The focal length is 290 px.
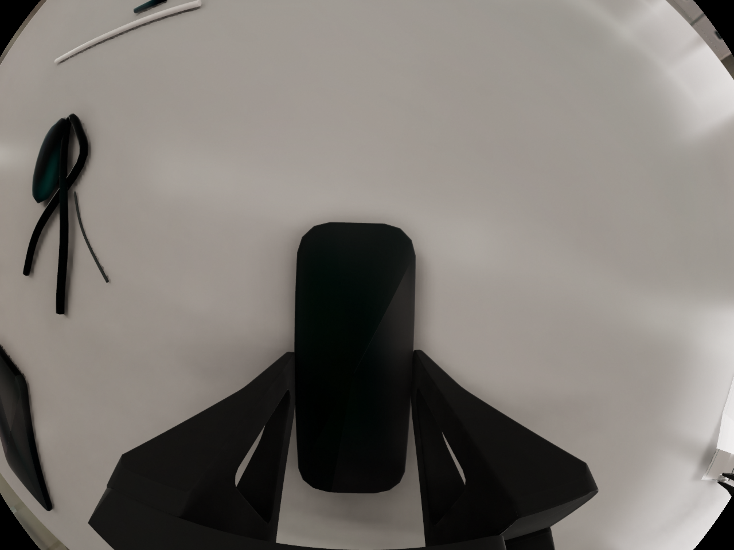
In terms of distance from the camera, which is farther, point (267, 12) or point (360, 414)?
point (267, 12)

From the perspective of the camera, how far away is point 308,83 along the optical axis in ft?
0.425

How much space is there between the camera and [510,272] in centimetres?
12.7

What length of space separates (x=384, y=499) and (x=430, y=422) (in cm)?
7.1

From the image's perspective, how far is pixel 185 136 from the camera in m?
0.126

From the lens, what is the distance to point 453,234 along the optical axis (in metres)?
0.127

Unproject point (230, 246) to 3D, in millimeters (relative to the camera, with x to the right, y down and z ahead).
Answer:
(-62, -13, 124)

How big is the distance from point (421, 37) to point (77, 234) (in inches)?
9.65

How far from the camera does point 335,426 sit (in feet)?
0.340

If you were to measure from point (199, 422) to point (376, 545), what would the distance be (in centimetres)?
14.2

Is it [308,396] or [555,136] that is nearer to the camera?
[308,396]

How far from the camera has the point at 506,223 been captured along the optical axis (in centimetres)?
12.8

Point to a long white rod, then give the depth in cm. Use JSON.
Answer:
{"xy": [171, 11], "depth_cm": 12.7}

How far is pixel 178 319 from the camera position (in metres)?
0.121

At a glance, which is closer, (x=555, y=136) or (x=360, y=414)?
(x=360, y=414)

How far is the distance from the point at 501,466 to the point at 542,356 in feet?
0.349

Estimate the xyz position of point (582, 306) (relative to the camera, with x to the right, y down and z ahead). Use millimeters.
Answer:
(115, 17, 127)

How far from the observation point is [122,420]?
0.116m
